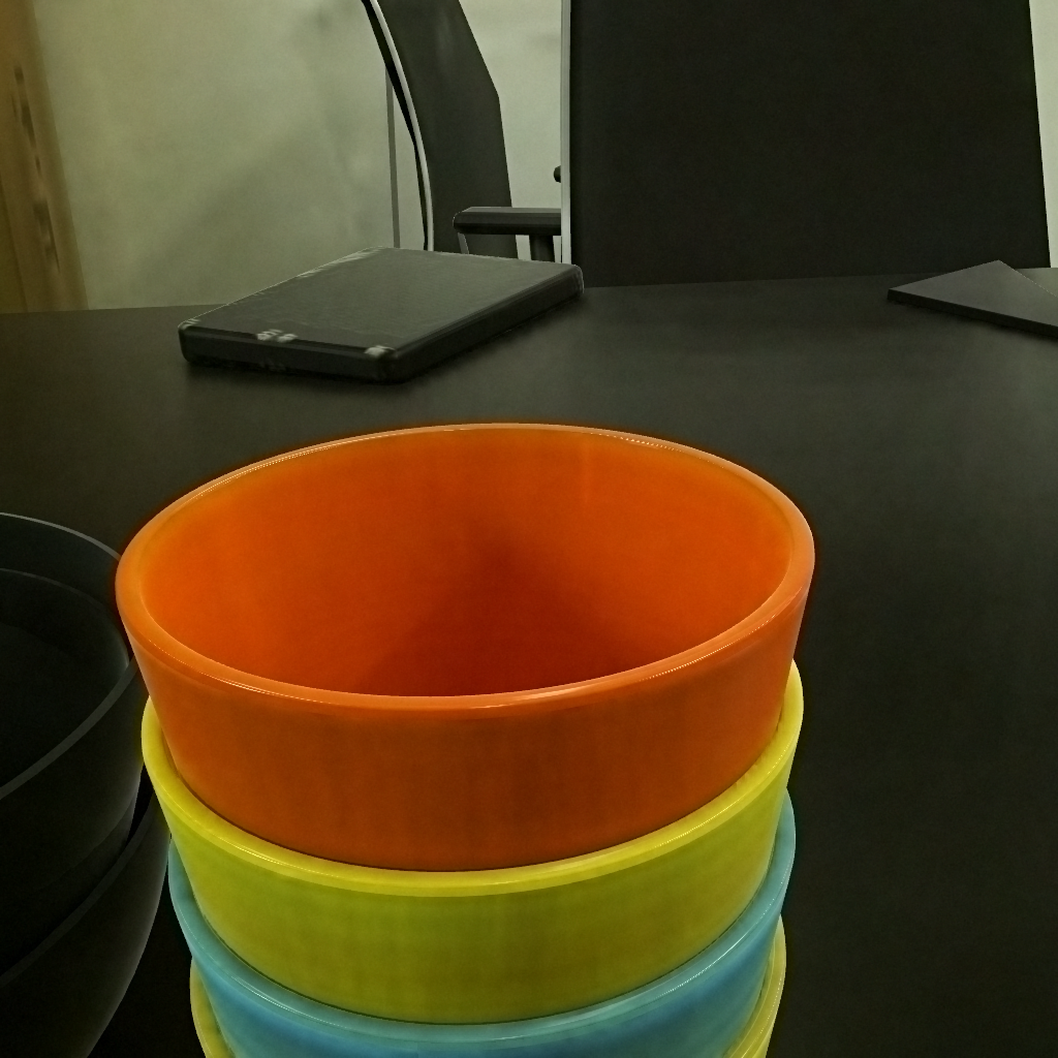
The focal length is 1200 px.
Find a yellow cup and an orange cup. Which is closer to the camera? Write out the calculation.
Yellow cup: pixel (369, 936), depth ≈ 11.5 cm
Orange cup: pixel (442, 645), depth ≈ 18.0 cm
Comparison: 11.5 < 18.0
Closer: yellow cup
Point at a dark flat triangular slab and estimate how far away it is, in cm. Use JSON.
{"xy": [972, 285], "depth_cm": 87.1}
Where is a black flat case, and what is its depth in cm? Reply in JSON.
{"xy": [432, 321], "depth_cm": 76.6}
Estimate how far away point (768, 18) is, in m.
1.13
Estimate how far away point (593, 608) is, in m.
0.17
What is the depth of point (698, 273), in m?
1.18
